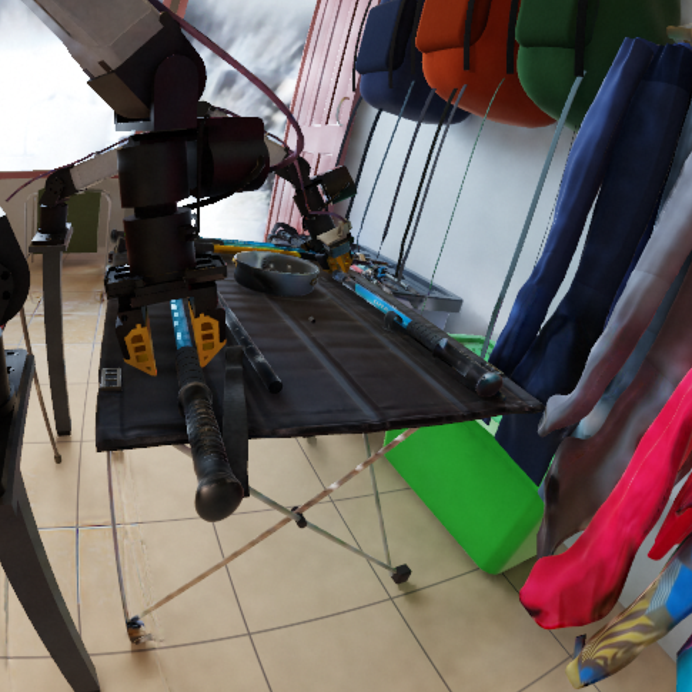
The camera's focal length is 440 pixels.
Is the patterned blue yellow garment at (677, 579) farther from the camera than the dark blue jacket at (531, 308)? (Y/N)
N.
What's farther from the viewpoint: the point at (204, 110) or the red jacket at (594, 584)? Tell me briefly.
the point at (204, 110)
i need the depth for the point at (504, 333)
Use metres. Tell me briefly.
Estimated at 0.648 m.
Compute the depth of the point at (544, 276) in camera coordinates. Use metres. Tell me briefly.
0.572 m from the camera.
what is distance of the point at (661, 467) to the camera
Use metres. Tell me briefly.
Approximately 0.354 m.
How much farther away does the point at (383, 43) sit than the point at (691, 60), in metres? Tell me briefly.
Approximately 0.782 m.
